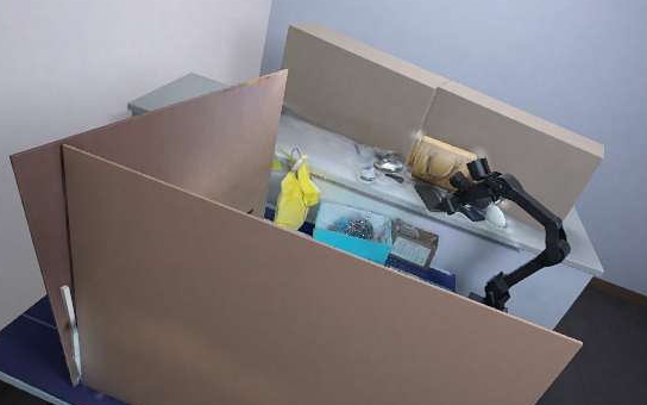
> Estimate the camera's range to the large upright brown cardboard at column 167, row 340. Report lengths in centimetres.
The large upright brown cardboard at column 167, row 340 sits about 87 cm away.
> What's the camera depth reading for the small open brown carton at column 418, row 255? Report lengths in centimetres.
Close to 160 cm.
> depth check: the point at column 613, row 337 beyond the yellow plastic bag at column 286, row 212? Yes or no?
Yes.
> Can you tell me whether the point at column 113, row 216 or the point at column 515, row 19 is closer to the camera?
Closer: the point at column 113, row 216
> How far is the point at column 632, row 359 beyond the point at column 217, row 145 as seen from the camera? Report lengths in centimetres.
I'd say 147 cm.
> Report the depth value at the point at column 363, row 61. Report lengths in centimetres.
It's 171 cm away.
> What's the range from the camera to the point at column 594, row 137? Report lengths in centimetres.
Estimated at 254 cm.
